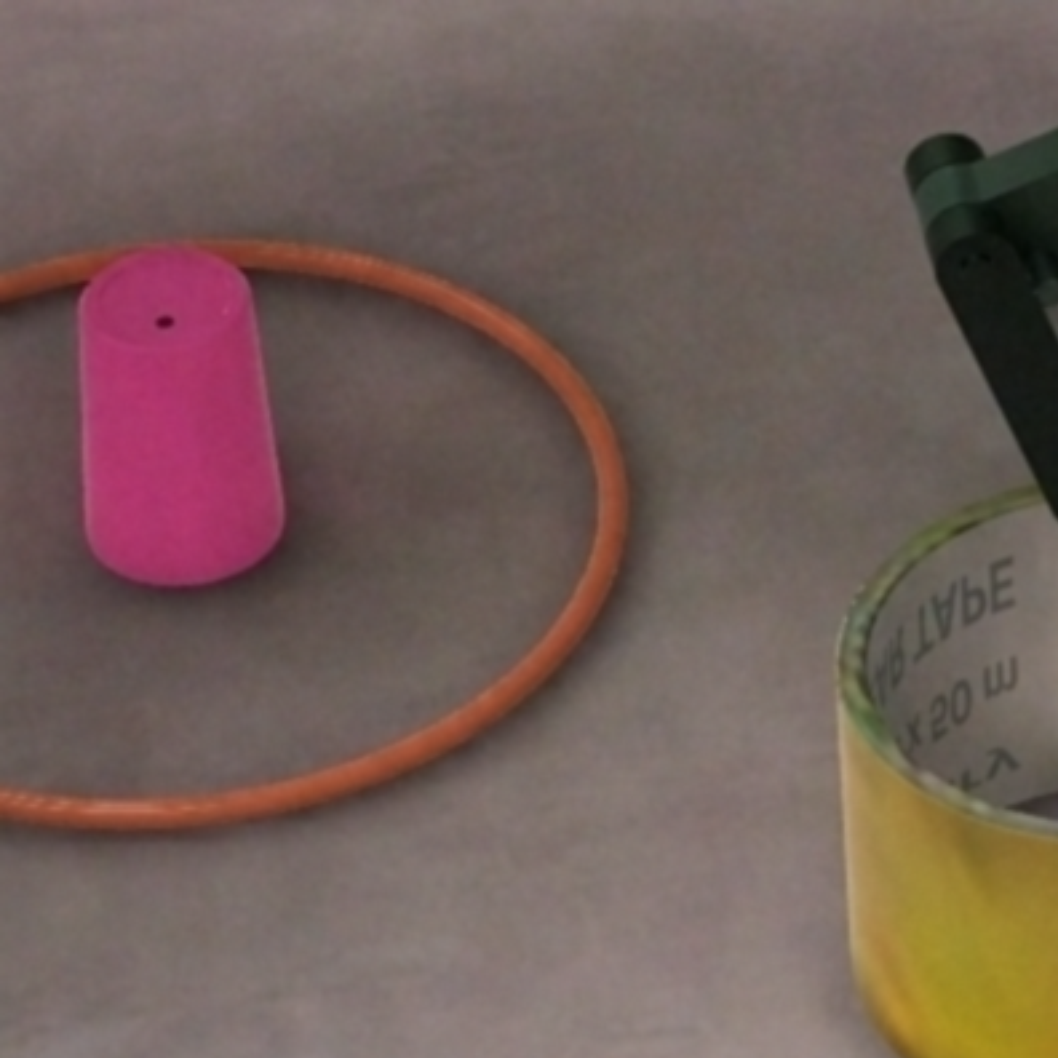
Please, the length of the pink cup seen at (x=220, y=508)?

0.2 feet

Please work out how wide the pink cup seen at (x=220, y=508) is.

0.1 feet

